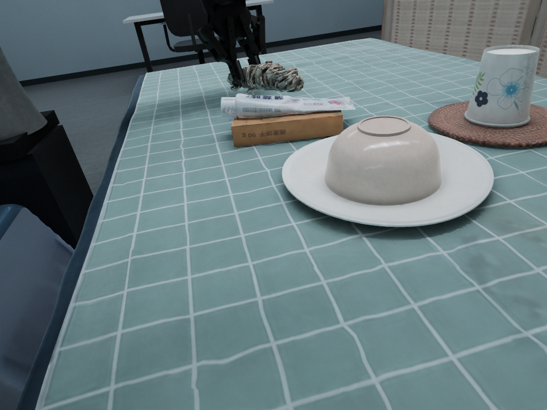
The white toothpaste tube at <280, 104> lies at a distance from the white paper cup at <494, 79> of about 25.7 cm.
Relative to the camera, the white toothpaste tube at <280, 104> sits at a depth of 48.7 cm.
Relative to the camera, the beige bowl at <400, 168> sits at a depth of 31.5 cm.
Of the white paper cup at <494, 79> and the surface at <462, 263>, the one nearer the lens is the surface at <462, 263>.
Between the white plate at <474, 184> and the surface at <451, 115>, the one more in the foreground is the white plate at <474, 184>.
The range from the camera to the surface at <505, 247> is 27.0 cm.
